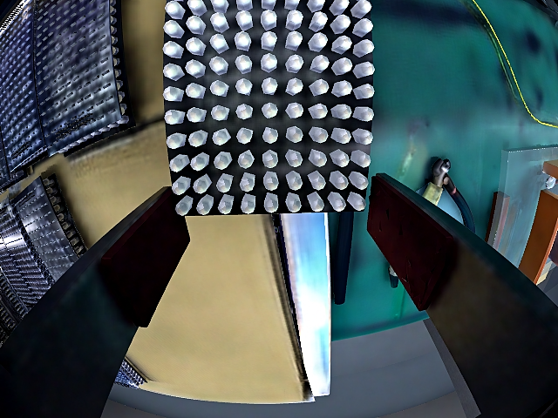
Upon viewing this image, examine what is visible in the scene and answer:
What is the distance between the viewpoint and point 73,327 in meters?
0.027

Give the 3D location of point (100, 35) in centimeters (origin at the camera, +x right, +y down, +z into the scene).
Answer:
(-9.2, -8.9, 7.4)

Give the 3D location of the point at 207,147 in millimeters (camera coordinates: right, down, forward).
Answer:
(-23, -20, 72)

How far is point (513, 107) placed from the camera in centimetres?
12.5

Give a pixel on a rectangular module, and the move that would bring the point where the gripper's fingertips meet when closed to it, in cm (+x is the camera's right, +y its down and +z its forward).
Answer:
(46,219), offset (-17.4, 0.7, 3.7)

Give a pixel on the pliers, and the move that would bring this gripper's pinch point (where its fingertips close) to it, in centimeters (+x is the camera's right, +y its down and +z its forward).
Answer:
[431,191], offset (11.3, -1.3, 6.8)

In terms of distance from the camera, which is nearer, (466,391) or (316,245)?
(316,245)

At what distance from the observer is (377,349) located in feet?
4.640

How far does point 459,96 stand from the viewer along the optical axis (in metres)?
0.130

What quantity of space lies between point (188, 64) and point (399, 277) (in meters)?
0.083

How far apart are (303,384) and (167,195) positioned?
10.73 inches

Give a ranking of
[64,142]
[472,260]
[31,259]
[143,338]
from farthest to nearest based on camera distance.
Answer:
[143,338] → [31,259] → [64,142] → [472,260]

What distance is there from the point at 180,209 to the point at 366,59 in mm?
77

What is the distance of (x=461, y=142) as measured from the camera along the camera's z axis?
0.474 feet

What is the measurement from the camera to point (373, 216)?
7.8cm

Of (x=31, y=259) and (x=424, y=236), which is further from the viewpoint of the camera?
(x=31, y=259)

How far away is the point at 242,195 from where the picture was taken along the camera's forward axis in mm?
79

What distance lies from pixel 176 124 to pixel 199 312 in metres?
0.156

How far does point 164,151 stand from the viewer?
0.122m
